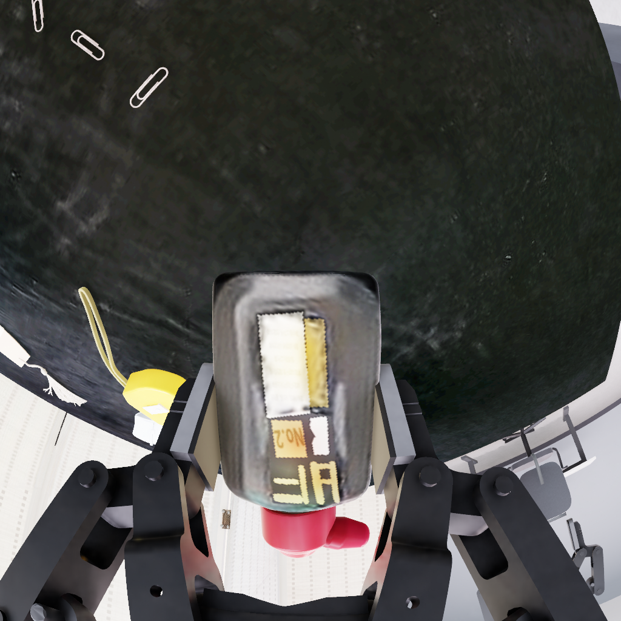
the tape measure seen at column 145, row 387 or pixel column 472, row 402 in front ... the tape measure seen at column 145, row 387
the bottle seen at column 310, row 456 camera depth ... 0.09 metres
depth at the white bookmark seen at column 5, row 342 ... 0.25 metres
